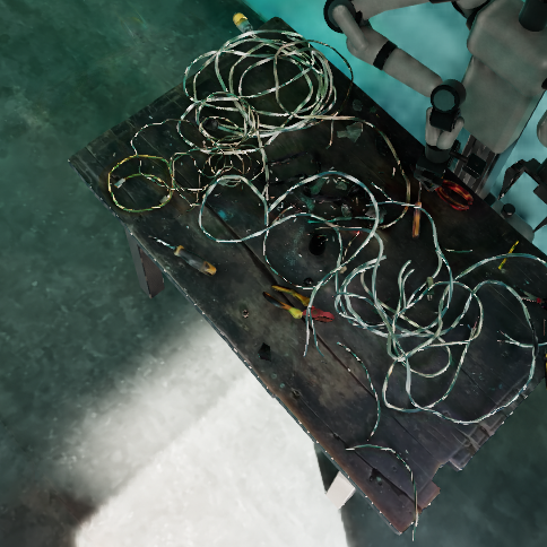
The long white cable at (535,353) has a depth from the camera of 1.85 m.
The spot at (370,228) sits 1.98 m from the camera.
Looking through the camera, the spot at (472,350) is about 1.88 m away.
